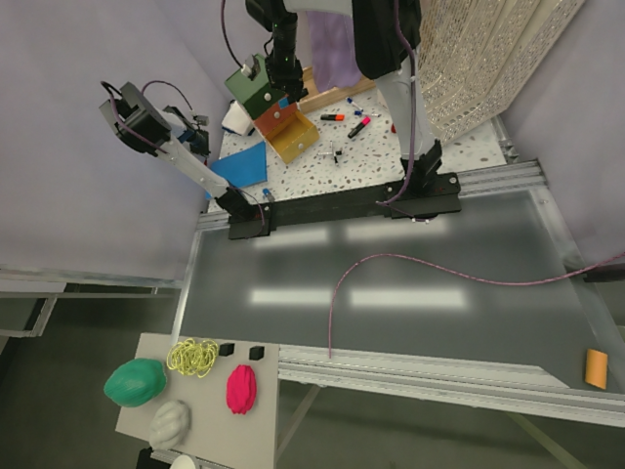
> Find the distance between the orange cylinder seen at (595, 359) and the camera.
Options: 0.35 metres | 0.20 metres
0.35 metres
> Which of the point at (401, 448) and the pink cloth seen at (239, 390) is at the front, depth-wise?
Options: the pink cloth seen at (239, 390) | the point at (401, 448)
the pink cloth seen at (239, 390)
> For this image, determine the depth of the point at (348, 7).
Options: 0.09 metres | 0.29 metres | 0.13 metres | 0.19 metres
0.29 metres
> How far is the point at (526, 439) from me, looking through this camera?
Options: 0.56 metres | 0.85 metres
0.85 metres
> Say which is more distant from the camera: the point at (250, 345) or the point at (423, 296).
Options: the point at (250, 345) | the point at (423, 296)
the point at (250, 345)
